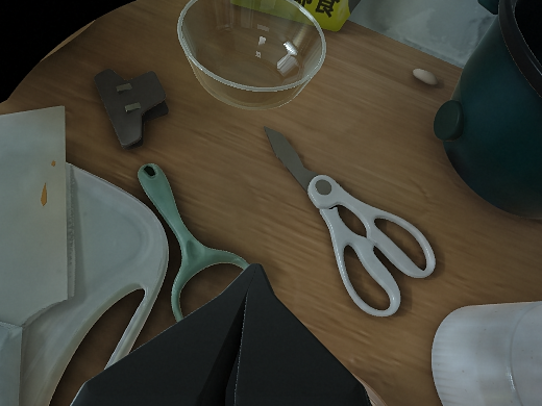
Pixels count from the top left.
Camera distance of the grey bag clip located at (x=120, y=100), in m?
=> around 0.272 meters
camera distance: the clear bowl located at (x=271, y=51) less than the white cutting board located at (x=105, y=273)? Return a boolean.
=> false
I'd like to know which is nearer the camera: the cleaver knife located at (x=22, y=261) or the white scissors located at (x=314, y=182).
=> the cleaver knife
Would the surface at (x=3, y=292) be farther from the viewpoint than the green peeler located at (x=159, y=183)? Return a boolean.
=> false
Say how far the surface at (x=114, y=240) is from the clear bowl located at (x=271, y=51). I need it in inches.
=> around 9.1 inches
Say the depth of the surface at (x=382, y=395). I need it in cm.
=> around 22.2 centimeters
